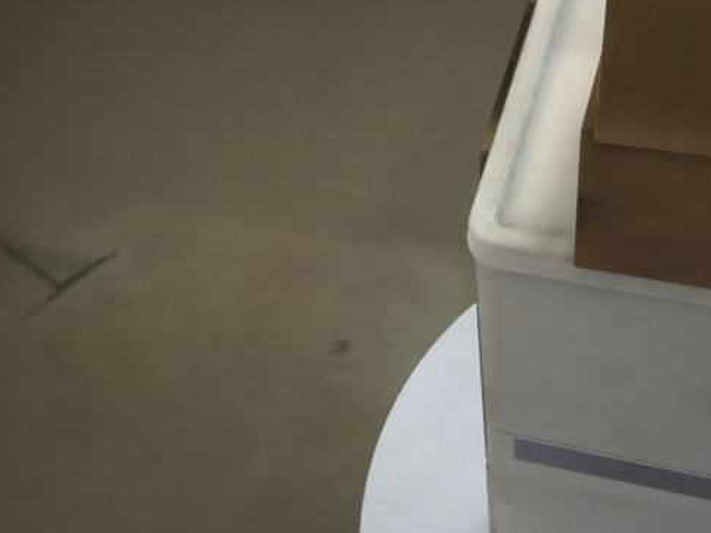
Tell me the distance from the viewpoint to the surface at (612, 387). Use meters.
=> It's roughly 0.87 m from the lens.
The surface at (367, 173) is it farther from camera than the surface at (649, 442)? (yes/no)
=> Yes
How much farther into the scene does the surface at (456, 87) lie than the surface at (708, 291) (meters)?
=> About 2.21 m further away.
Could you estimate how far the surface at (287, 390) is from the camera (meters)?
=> The depth is 2.56 m.
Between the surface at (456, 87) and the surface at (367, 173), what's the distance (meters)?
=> They're about 0.30 m apart.
